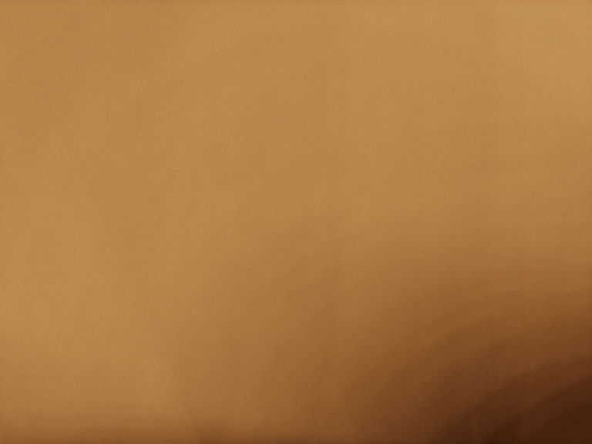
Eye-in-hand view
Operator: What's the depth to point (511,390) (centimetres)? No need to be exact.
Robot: 9 centimetres
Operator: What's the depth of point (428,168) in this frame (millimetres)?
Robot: 93 millimetres
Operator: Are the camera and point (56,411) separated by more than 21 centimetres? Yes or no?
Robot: no
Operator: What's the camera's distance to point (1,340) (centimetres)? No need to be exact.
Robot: 9 centimetres
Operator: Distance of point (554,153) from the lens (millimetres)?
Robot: 93 millimetres
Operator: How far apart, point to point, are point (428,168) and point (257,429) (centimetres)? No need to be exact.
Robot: 5 centimetres
